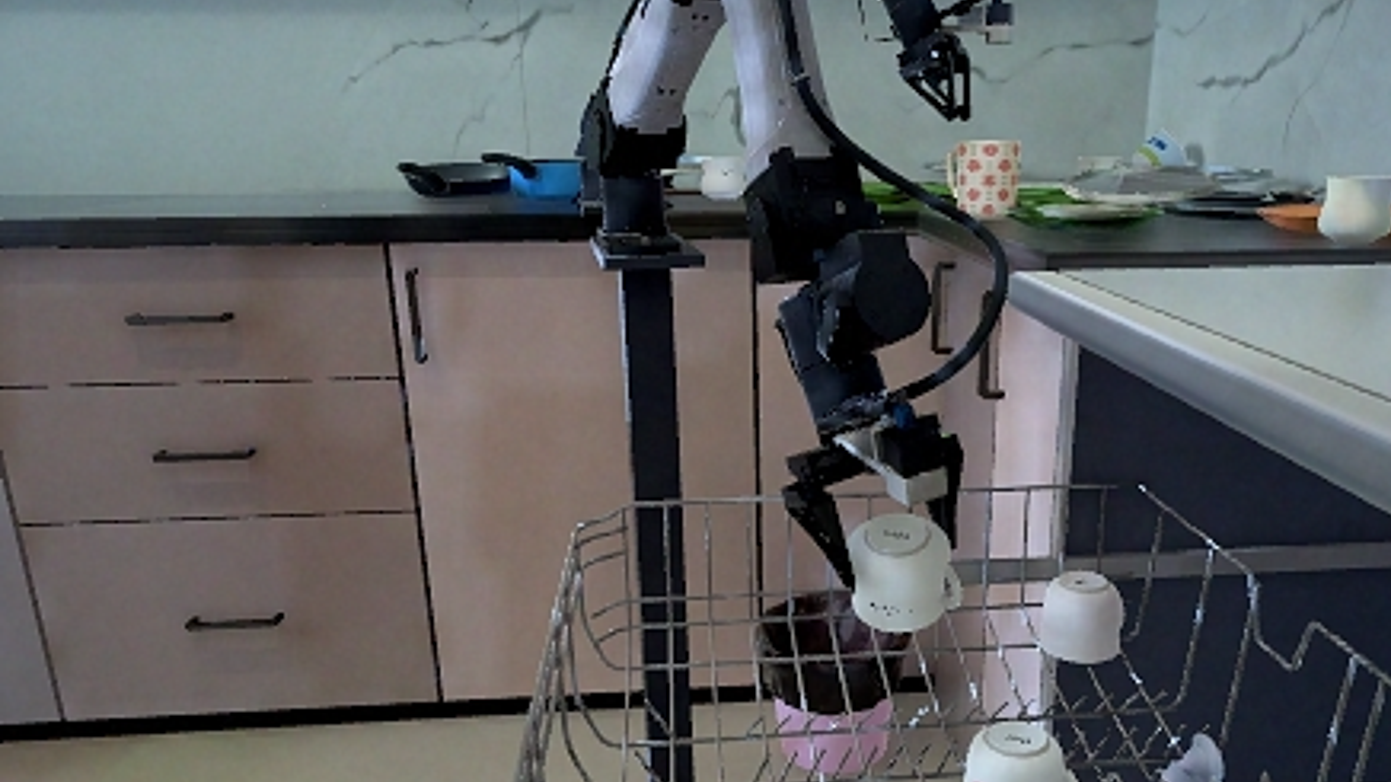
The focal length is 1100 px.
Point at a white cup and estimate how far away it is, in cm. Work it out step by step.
Location: (901, 579)
Edges: (898, 514), (910, 631)
Apparent size = √((910 − 898)² + (631 − 514)²) = 118 px
Real size ≈ 8.4 cm
Distance from the camera = focal length × real size / apparent size = 1100 × 8.4 / 118 = 78.3 cm
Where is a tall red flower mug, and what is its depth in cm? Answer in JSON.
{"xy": [987, 199], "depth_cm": 140.1}
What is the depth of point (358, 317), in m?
1.591
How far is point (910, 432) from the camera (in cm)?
68.5
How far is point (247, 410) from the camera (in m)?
1.614
